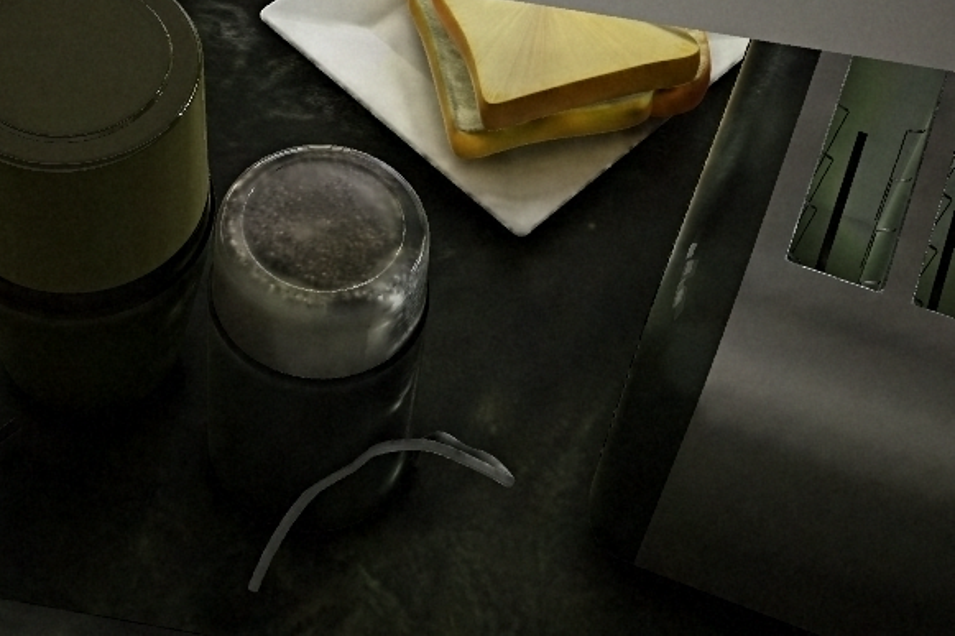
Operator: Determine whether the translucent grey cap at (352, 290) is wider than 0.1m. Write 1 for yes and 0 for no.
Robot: 0
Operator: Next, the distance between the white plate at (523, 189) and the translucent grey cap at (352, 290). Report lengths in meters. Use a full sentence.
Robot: The actual distance between the white plate at (523, 189) and the translucent grey cap at (352, 290) is close to 0.243m.
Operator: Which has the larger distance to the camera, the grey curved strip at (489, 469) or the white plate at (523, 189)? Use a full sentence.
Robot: Between the grey curved strip at (489, 469) and the white plate at (523, 189), the one lying at greater depth is the white plate.
